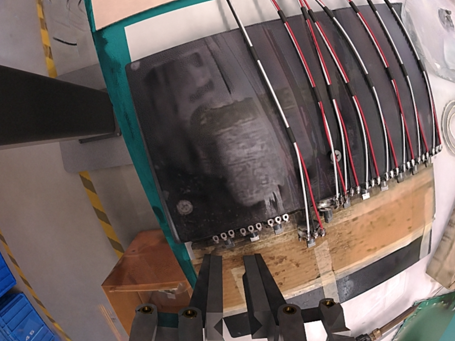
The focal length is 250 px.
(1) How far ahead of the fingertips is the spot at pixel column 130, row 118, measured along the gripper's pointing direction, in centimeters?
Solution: About 1.6 cm.
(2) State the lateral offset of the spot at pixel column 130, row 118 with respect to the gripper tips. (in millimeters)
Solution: Left 72 mm.
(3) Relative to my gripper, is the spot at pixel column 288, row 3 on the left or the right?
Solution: Right.
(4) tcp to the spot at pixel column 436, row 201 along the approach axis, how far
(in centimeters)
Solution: About 2.3 cm.
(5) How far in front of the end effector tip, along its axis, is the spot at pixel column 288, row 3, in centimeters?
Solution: About 1.1 cm.
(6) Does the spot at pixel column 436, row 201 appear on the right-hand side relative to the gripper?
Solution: Yes.
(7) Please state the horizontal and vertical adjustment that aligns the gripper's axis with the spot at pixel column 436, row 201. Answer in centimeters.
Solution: Right 20.4 cm, then up 2.6 cm.
